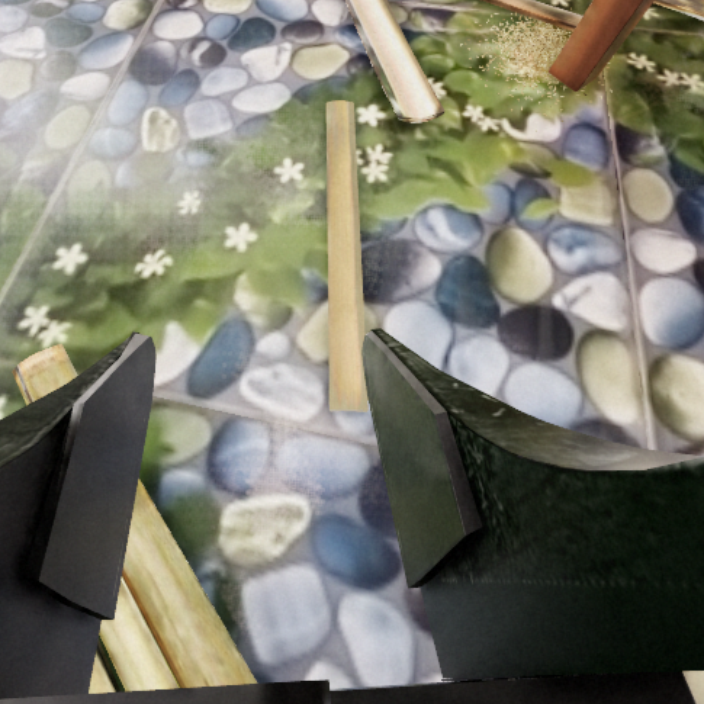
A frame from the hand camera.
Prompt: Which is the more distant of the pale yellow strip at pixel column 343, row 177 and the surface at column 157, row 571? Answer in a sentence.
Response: The farther one is the pale yellow strip at pixel column 343, row 177.

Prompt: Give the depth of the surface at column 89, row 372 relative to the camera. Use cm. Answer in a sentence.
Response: I'd say 11 cm.

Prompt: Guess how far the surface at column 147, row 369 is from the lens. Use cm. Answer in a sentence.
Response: It's 13 cm away.

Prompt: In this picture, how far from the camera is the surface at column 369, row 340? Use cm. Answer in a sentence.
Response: I'd say 14 cm.

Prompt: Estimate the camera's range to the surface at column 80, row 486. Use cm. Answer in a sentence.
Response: The depth is 9 cm.

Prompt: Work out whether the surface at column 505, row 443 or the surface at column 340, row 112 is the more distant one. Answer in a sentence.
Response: The more distant is the surface at column 340, row 112.

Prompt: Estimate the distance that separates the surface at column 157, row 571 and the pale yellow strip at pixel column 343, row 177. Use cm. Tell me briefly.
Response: Somewhere around 26 cm.

